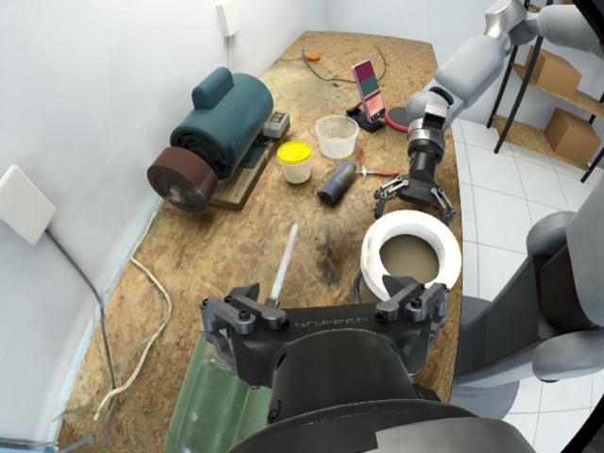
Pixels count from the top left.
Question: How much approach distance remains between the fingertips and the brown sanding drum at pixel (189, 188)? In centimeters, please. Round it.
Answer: 27

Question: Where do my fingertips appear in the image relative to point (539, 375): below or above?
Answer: above

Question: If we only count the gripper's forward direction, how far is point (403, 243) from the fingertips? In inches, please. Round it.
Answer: 4

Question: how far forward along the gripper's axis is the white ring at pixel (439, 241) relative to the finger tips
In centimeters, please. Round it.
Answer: 6

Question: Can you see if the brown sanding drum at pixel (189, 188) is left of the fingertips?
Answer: yes

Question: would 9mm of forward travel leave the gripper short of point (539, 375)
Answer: yes

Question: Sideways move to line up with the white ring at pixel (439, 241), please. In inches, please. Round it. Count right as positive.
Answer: 6

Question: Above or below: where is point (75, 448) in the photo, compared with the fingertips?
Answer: below

